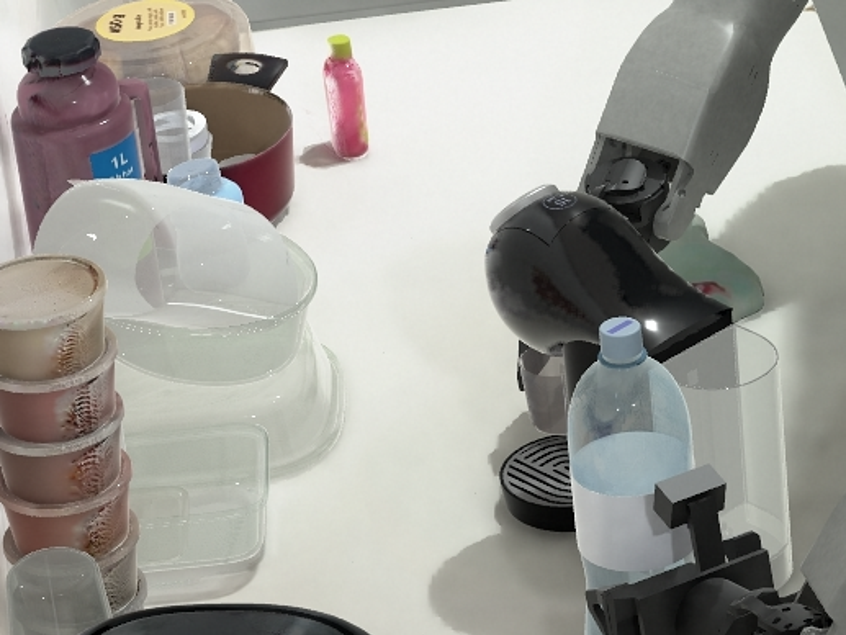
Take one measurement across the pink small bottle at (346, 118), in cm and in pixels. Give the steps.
Real size ≈ 9.0 cm
Endpoints: (341, 62), (351, 158)
Apparent size = √((351 − 341)² + (158 − 62)²) = 97 px
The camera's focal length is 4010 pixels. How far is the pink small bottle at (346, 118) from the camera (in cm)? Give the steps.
Depth = focal length × real size / apparent size = 4010 × 9.0 / 97 = 372.1 cm
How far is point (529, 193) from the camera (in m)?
2.910
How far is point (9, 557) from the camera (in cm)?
275.5
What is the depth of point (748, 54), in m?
3.191
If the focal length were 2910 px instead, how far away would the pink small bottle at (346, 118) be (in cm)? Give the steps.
Depth = focal length × real size / apparent size = 2910 × 9.0 / 97 = 270.0 cm
